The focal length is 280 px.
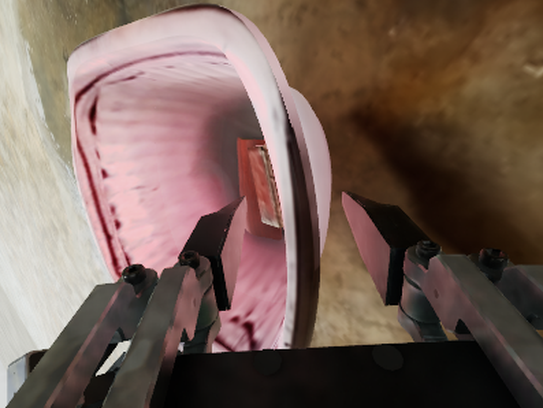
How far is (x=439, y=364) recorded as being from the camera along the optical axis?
0.044 metres

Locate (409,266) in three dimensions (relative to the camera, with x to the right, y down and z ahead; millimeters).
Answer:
(34, 15, 70)

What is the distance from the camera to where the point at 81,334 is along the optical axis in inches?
1.82

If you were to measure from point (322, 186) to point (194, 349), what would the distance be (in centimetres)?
12.2

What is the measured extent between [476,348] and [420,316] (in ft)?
0.089

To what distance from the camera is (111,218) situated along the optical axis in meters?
0.237

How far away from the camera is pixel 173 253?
0.276 metres

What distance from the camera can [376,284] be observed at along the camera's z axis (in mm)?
91

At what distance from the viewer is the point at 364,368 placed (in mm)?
44

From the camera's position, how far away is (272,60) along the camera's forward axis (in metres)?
0.096

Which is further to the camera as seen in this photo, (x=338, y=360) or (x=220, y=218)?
(x=220, y=218)

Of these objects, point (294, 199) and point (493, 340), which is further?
point (294, 199)

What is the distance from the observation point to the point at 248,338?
0.650ft

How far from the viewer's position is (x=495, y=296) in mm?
47

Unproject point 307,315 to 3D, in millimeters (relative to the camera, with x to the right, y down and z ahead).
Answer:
(15, 46, 120)

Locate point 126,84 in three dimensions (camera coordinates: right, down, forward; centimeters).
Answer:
(-10.7, -9.0, 19.8)

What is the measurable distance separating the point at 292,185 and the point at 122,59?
0.463 ft

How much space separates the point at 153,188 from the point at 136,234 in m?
0.045

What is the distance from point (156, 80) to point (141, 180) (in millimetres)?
92

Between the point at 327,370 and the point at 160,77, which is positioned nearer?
the point at 327,370

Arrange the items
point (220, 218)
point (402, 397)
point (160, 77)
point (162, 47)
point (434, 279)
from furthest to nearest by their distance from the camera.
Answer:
point (160, 77), point (162, 47), point (220, 218), point (434, 279), point (402, 397)

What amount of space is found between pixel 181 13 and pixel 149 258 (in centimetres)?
21.4

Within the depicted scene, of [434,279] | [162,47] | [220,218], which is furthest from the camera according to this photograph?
[162,47]
